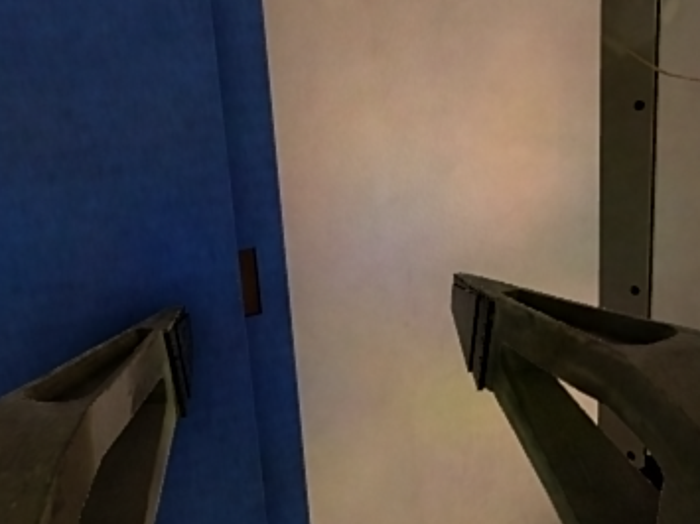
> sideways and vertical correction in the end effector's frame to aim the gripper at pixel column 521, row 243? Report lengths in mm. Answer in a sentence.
To line the gripper up with pixel column 521, row 243 in its own frame, it should move 112 millimeters right and 37 millimeters down.
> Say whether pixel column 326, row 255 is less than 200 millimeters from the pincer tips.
yes
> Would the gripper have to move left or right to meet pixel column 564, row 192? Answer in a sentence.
To center on pixel column 564, row 192, the arm must translate right.
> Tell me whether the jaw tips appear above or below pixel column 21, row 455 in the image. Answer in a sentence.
The jaw tips appear above pixel column 21, row 455 in the image.
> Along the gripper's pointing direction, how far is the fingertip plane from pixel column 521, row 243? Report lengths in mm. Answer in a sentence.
The approach depth from the fingertips to pixel column 521, row 243 is about 117 millimeters.
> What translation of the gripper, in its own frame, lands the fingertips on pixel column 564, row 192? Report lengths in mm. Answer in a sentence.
Using the gripper's own axes, the move from the fingertips to pixel column 564, row 192 is 136 millimeters right, 17 millimeters down and 132 millimeters forward.
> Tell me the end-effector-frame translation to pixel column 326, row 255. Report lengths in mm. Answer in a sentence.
In the end effector's frame, the offset from the fingertips to pixel column 326, row 255 is 12 millimeters right, 24 millimeters down and 84 millimeters forward.
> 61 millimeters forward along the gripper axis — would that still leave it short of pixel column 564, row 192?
yes
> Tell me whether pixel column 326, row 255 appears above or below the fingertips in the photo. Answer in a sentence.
In the photo, pixel column 326, row 255 is above the fingertips.
